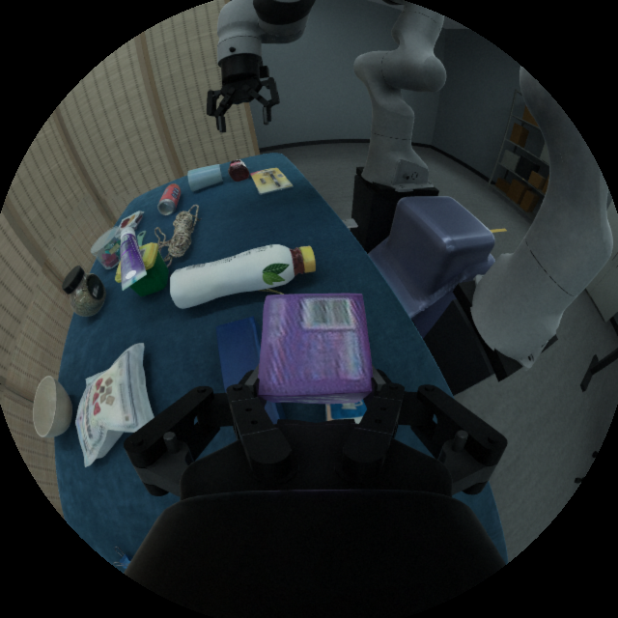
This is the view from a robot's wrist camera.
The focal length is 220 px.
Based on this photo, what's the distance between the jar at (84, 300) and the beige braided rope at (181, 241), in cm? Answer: around 25.0 centimeters
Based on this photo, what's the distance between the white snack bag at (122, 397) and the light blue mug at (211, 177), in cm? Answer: around 65.4 centimeters
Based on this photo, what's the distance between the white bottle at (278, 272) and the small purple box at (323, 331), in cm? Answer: around 18.3 centimeters
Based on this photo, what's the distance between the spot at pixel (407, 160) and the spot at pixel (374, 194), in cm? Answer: around 13.4 centimeters
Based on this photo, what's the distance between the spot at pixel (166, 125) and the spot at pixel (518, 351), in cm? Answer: around 148.1 centimeters
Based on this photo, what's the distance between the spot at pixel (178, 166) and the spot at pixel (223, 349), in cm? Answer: around 120.7 centimeters
